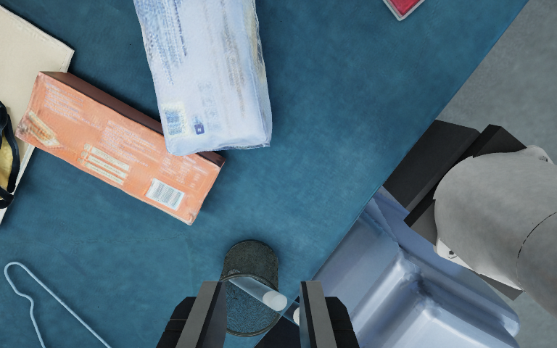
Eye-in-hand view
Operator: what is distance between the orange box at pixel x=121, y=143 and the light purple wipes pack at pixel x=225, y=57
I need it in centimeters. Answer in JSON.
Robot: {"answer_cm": 17.1}
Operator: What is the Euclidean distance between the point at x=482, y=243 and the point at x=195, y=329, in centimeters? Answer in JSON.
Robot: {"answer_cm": 36.3}
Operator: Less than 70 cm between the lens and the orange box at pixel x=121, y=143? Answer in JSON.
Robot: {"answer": true}
